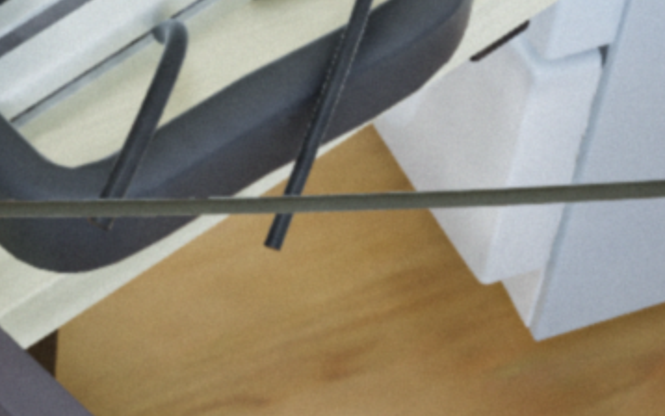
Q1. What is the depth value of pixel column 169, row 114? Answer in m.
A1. 1.22

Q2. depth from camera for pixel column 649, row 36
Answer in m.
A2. 1.94

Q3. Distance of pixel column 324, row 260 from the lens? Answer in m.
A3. 2.22

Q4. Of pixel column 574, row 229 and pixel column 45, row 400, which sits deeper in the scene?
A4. pixel column 574, row 229

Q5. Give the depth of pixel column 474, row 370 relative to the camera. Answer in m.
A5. 2.19

